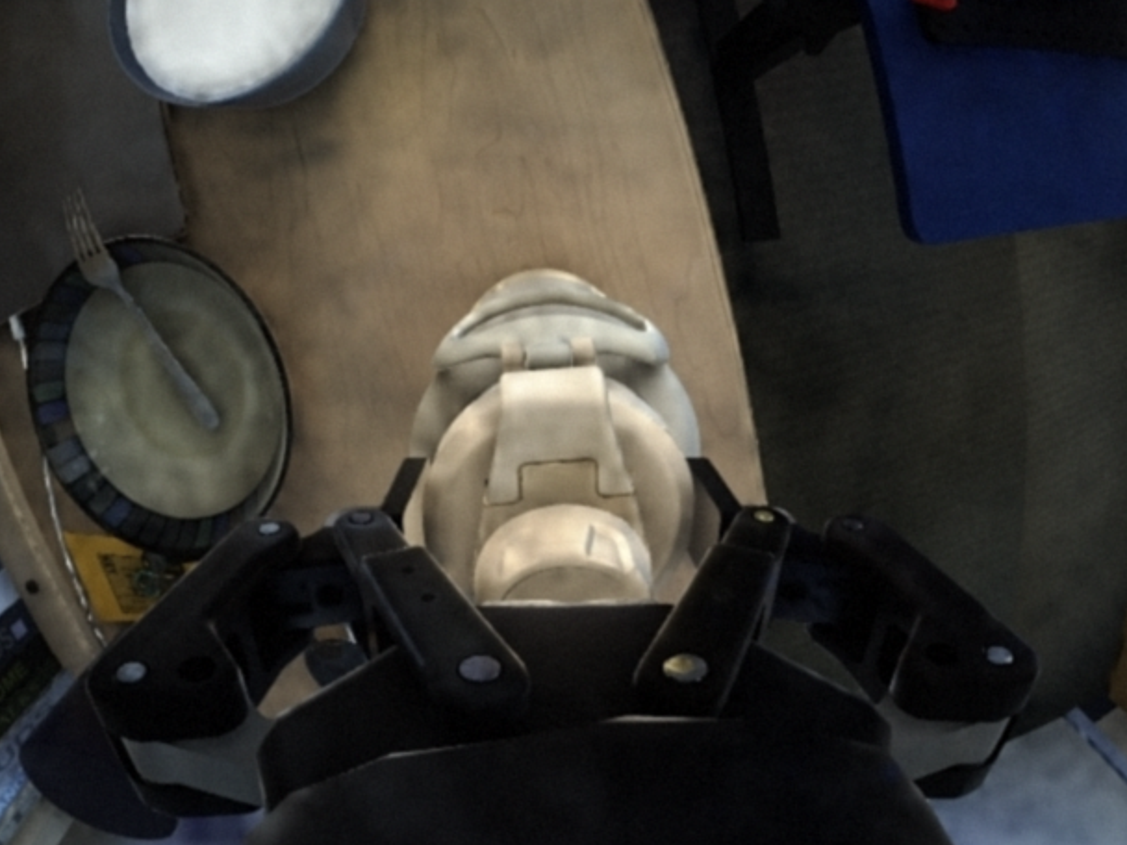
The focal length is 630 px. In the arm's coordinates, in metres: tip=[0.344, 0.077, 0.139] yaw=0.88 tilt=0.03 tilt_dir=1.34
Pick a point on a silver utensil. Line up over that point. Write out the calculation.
Silver utensil: pixel (104, 265)
Where the gripper would land: (536, 350)
Offset right in the picture ≈ -0.255 m
Offset up in the picture ≈ 0.062 m
Picture right, in the arm's axes = (cos(yaw), sin(yaw)) = (cos(0.88), sin(0.88)) = (0.637, 0.771)
Picture up, in the arm's axes = (-sin(yaw), cos(yaw)) = (-0.771, 0.637)
Move = offset right × picture right + offset up × picture up = -0.255 × (0.637, 0.771) + 0.062 × (-0.771, 0.637) = (-0.210, -0.157) m
Goal = tip + move = (0.344, 0.077) + (-0.210, -0.157) = (0.134, -0.080) m
Length of the move = √((-0.210)² + (-0.157)²) = 0.262 m
Already lined up (within 0.02 m)? 0.262 ≥ 0.02, so no
